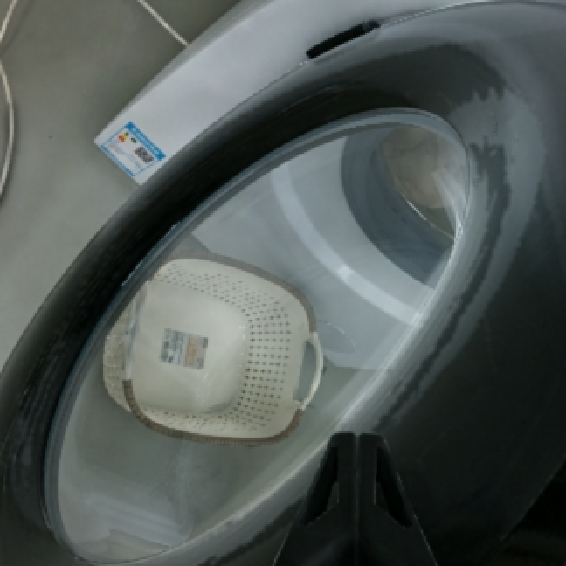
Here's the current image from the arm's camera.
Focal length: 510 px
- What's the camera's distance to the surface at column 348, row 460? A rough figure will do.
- 8 centimeters
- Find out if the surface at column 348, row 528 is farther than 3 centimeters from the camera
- Yes
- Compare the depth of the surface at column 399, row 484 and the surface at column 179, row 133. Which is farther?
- The surface at column 179, row 133
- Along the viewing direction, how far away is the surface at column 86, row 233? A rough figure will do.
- 70 centimeters
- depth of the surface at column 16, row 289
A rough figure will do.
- 63 centimeters
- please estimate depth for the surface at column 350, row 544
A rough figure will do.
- 7 centimeters
